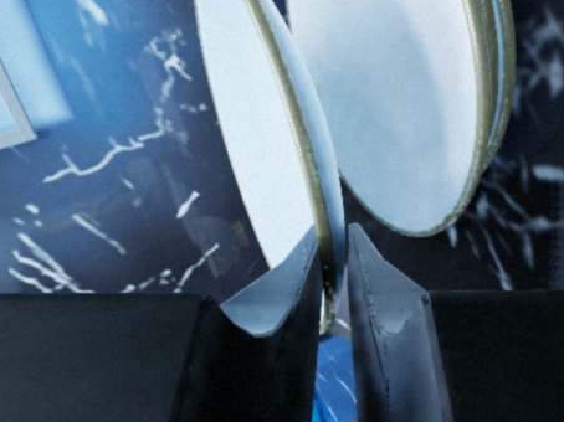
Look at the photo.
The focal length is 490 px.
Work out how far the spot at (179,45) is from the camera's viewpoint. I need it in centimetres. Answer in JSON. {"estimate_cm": 52}
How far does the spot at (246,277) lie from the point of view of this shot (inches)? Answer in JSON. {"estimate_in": 27}
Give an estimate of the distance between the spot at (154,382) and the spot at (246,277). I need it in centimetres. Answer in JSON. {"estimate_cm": 65}
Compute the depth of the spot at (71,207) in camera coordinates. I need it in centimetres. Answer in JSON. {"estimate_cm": 55}
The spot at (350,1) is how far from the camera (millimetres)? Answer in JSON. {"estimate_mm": 199}
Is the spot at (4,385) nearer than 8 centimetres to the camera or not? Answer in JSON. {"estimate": true}
